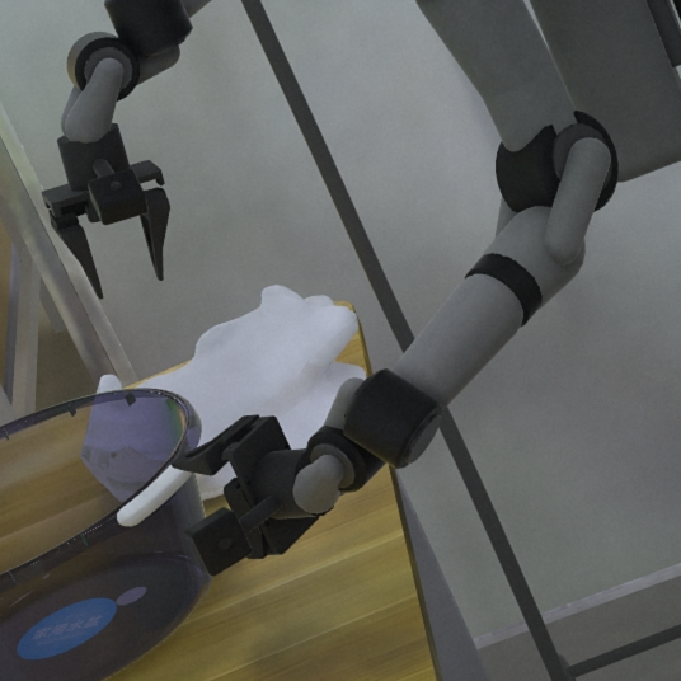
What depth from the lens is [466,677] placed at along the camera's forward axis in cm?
356.0

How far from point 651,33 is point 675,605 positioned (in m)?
1.499

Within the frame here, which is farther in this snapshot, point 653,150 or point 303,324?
point 303,324

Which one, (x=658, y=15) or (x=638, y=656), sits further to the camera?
(x=638, y=656)

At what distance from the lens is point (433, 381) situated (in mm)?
2540

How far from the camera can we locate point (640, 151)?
2.800m

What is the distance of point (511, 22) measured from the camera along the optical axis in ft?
8.596

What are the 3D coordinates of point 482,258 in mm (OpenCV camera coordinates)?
(117, -68, 2621)

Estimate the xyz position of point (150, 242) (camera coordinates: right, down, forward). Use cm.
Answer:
(-17.0, -8.8, 285.1)

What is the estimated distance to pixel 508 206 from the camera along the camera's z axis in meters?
2.677

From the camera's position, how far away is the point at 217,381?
313.6 centimetres

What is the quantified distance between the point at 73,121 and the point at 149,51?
90 millimetres

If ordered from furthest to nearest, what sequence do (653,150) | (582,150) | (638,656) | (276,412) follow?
(638,656) → (276,412) → (653,150) → (582,150)

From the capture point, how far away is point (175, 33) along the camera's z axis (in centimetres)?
277.8

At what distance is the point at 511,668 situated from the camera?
415.1 centimetres

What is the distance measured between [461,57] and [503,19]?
0.050 m

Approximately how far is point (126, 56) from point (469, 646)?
102.7 cm

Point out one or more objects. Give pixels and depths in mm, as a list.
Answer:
- black clothes rack (522, 595): 3557 mm
